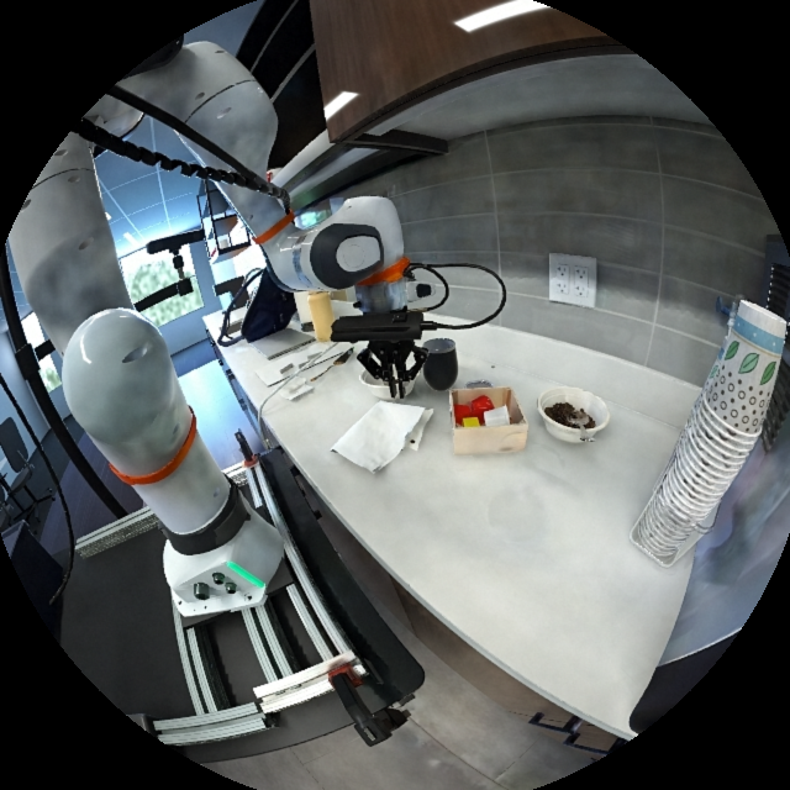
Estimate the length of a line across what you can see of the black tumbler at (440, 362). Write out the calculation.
True span ≈ 13.3 cm
Endpoints: (440, 338), (440, 391)
Apparent span = 391 - 338 = 53 px
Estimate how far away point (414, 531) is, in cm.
38.4
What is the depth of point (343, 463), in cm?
52.9
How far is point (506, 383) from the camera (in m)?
0.691
